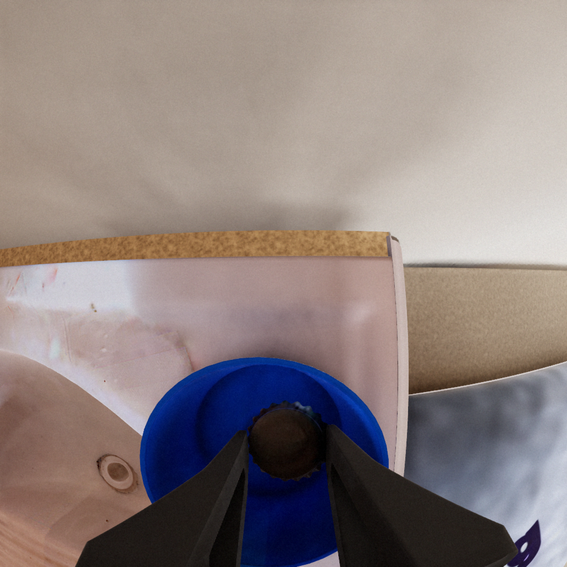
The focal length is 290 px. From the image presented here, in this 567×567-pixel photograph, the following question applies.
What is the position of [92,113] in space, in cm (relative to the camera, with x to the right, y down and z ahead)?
(-5.6, -5.0, 6.3)

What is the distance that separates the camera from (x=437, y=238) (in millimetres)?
176

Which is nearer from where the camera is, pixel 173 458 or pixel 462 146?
pixel 462 146

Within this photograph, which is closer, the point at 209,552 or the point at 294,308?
the point at 209,552

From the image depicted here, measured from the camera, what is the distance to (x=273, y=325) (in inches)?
6.30

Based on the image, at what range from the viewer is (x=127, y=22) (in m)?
0.038

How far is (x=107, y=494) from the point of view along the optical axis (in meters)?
0.332

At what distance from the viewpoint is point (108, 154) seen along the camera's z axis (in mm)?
84

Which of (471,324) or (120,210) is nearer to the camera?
(120,210)

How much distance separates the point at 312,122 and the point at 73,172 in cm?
9.3

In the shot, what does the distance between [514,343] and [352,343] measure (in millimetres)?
226

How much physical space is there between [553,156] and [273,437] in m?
0.155

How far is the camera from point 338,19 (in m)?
0.043

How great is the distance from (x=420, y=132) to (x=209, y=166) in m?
0.075

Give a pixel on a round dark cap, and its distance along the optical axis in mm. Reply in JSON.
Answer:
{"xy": [290, 451], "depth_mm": 95}

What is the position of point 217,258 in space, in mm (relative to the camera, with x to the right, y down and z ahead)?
(-37, -14, 161)

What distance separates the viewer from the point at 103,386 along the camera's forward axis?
0.154 meters

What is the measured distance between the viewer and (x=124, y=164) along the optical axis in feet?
0.303

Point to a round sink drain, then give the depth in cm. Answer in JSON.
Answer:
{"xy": [113, 473], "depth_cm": 35.6}
